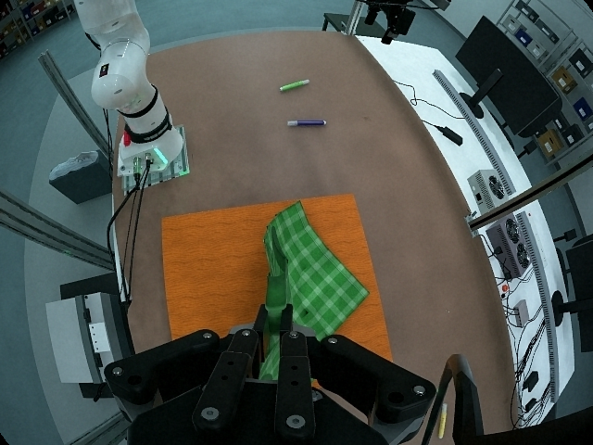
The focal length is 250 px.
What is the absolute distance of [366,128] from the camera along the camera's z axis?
857 millimetres

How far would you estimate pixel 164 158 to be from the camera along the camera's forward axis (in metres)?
0.63

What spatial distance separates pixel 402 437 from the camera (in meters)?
0.06

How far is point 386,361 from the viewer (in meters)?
0.09

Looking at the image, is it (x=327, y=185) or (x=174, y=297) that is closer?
(x=174, y=297)

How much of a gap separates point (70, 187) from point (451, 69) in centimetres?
257.5

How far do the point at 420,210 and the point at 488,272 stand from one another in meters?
0.39

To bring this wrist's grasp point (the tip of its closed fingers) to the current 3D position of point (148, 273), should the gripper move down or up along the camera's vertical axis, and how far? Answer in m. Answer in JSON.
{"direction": "down", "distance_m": 0.073}

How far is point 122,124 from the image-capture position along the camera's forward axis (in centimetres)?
72.5

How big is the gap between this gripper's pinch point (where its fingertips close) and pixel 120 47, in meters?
0.54

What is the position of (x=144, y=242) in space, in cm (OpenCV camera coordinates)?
(-42.6, 5.6, 61.1)

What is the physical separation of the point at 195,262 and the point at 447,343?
77.1cm

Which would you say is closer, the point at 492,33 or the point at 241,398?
the point at 241,398

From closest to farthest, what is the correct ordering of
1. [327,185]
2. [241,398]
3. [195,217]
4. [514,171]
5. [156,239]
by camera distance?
[241,398] → [195,217] → [156,239] → [327,185] → [514,171]

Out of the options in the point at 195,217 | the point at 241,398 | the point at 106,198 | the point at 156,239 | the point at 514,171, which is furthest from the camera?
the point at 106,198

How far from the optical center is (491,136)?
1037mm

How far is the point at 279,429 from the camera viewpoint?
5.3 cm

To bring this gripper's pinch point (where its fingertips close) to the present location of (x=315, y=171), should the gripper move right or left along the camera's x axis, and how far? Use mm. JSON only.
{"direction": "right", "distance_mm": 72}

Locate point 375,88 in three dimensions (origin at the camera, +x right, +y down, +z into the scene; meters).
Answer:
(0.348, -0.588, 0.955)

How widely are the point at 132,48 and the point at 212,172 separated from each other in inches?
16.91

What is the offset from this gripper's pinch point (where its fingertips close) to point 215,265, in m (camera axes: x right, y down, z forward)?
(-0.165, 0.031, 0.366)

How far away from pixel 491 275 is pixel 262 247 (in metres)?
0.85

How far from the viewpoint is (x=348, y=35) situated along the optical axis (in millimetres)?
1107

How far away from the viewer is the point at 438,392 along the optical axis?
79mm

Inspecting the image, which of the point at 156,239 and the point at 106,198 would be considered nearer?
the point at 156,239

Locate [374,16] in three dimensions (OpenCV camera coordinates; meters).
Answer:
(0.181, -0.476, 0.421)

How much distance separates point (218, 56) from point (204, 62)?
2.88 inches
